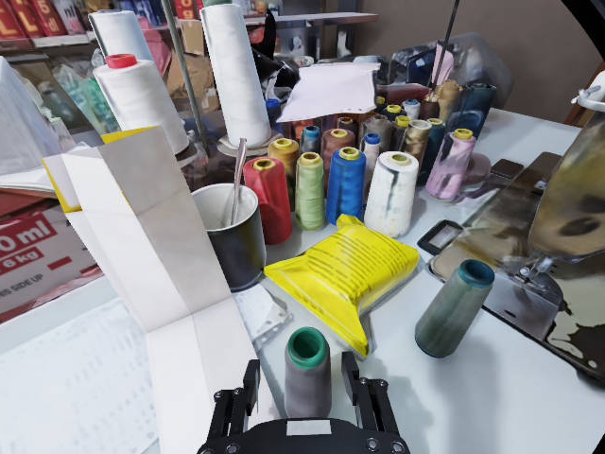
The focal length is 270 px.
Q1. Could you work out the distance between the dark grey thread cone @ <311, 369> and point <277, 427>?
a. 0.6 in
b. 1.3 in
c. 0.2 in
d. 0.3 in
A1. b

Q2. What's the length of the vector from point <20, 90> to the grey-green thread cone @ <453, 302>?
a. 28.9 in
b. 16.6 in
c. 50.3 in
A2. a

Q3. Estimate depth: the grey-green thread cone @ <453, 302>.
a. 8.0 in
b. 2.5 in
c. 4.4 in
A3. a

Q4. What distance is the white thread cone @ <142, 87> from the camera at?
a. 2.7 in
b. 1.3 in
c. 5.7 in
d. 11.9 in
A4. d

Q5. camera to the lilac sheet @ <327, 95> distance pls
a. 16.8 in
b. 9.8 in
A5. a

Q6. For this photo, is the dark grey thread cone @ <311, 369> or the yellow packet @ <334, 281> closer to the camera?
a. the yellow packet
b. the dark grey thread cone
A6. b

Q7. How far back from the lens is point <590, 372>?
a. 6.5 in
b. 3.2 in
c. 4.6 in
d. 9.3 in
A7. d

